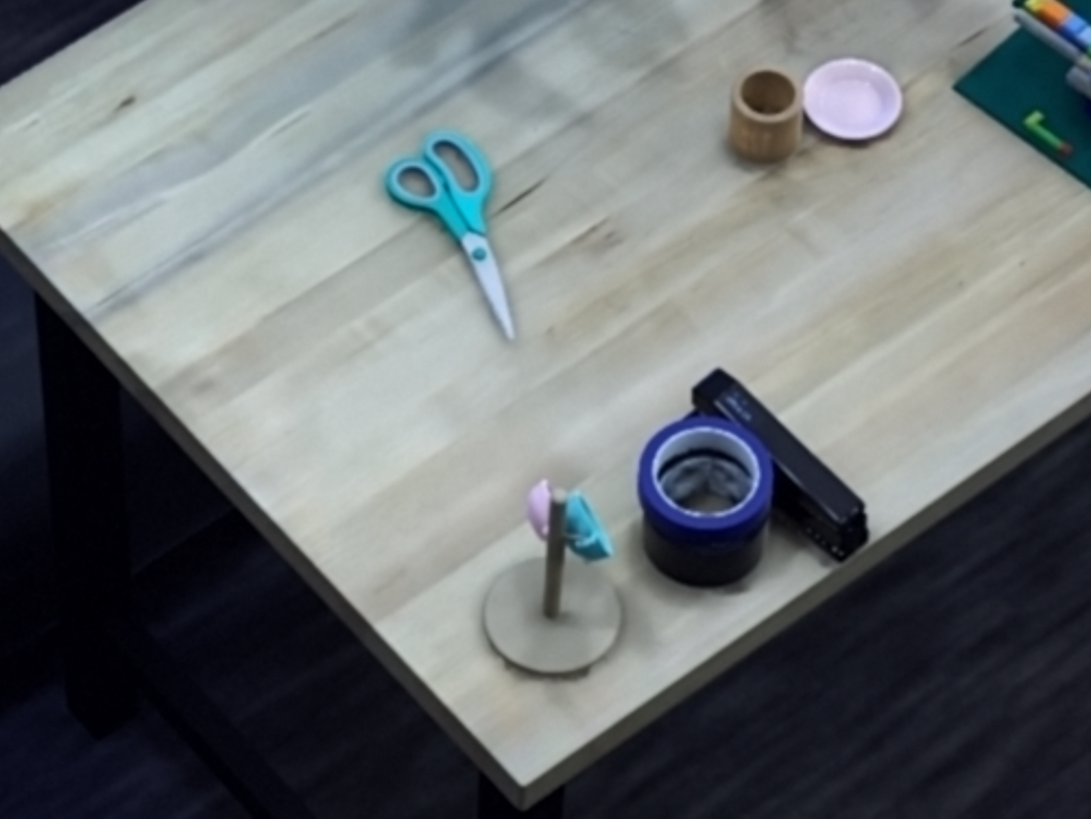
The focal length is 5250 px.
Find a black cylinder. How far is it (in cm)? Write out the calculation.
Position in the image: (740, 555)
Edge pixels: (645, 553), (765, 546)
Apparent size = √((765 − 645)² + (553 − 546)²) = 120 px
Physical size ≈ 9.1 cm
Depth = focal length × physical size / apparent size = 5250 × 9.1 / 120 = 398.1 cm
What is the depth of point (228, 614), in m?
4.934
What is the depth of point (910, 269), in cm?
413.1
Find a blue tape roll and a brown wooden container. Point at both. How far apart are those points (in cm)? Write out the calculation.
Blue tape roll: pixel (677, 520), depth ≈ 390.3 cm
Brown wooden container: pixel (760, 95), depth ≈ 419.6 cm
Gap in the image plane ≈ 33.7 cm
Depth gap = 419.6 − 390.3 = 29.3 cm
Distance = √(gap in the image plane² + depth gap²) = √(33.7² + 29.3²) = 44.7 cm
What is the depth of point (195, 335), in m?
4.081
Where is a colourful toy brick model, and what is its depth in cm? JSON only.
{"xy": [1083, 103], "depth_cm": 422.5}
